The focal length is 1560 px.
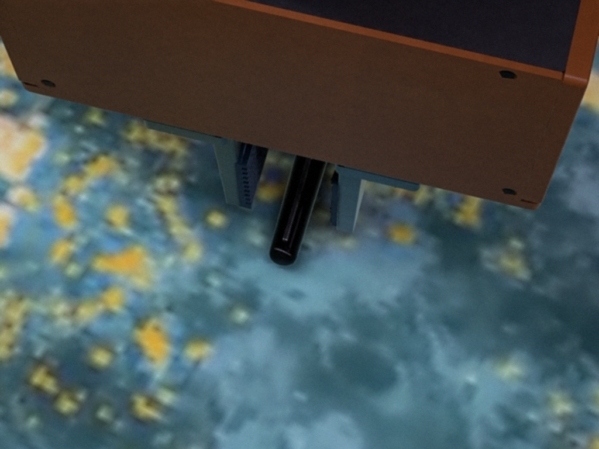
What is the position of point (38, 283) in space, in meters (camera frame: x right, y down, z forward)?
(-0.091, 0.021, 0.544)

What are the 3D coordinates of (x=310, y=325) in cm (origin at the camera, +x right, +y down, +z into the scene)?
(0.4, 3.5, 53.8)

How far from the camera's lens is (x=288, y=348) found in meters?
0.53

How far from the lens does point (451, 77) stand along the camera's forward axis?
385mm

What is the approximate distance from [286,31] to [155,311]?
180 millimetres

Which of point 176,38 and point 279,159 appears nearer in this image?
point 176,38

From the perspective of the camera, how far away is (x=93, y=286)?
21.41 inches

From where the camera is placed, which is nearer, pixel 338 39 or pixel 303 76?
pixel 338 39

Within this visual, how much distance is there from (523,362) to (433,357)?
3.1 cm

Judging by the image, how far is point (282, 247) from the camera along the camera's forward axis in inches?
21.18

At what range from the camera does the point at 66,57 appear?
17.11 inches

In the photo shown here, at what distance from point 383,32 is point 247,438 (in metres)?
0.19

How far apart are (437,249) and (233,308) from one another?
75 mm

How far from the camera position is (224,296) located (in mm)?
543

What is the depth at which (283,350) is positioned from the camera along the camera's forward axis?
0.53 metres

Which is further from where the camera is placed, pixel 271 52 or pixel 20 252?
pixel 20 252

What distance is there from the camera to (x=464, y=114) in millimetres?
403
